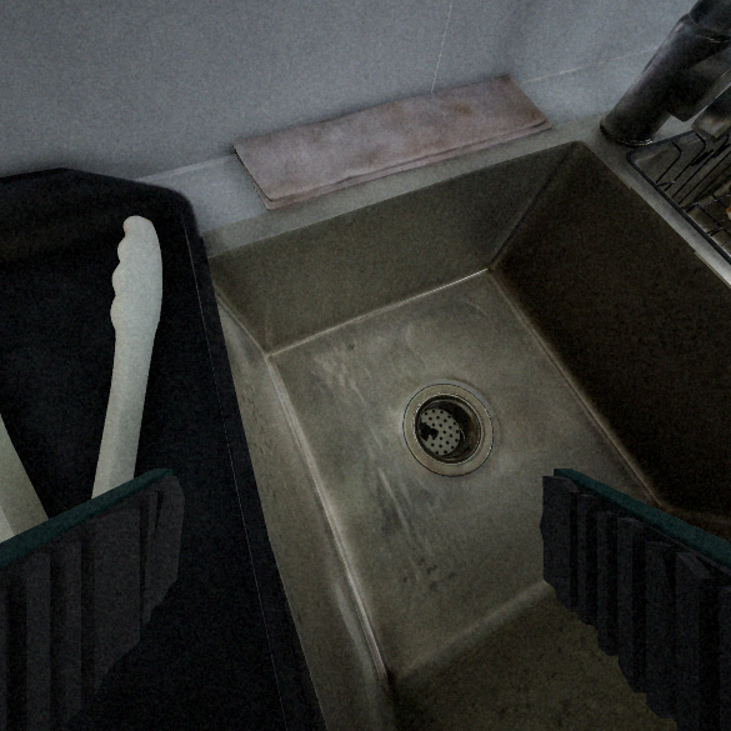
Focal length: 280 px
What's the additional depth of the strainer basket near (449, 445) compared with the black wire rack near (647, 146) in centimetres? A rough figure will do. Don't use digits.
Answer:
Thirteen centimetres.
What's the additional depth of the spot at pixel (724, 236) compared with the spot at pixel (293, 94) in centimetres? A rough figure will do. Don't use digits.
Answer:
Twenty-five centimetres.
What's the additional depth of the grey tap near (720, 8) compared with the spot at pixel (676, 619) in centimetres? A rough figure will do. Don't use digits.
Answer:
Sixteen centimetres.
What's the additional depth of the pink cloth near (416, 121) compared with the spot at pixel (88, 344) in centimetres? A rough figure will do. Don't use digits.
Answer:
Eight centimetres.
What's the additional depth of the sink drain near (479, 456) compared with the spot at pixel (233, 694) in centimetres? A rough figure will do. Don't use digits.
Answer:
Twenty-two centimetres.
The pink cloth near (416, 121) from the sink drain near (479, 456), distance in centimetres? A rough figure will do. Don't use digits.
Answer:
Thirty-five centimetres.
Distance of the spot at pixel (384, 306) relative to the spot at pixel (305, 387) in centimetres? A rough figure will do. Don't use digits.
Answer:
Fifteen centimetres.
